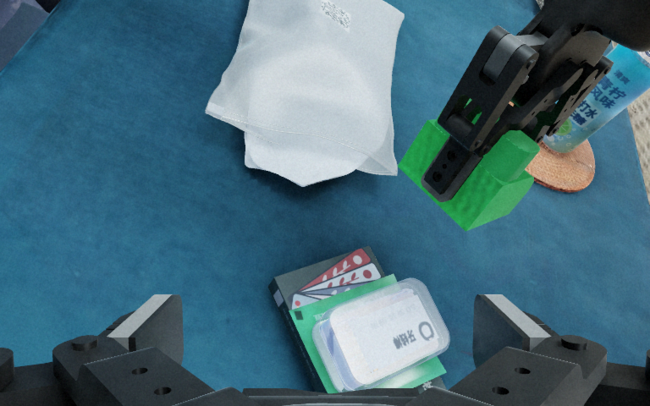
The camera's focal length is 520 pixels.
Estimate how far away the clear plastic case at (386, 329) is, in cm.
38.5
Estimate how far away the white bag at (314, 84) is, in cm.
49.9
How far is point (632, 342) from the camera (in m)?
0.531
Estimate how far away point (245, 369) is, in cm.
37.6
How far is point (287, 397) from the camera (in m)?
0.088
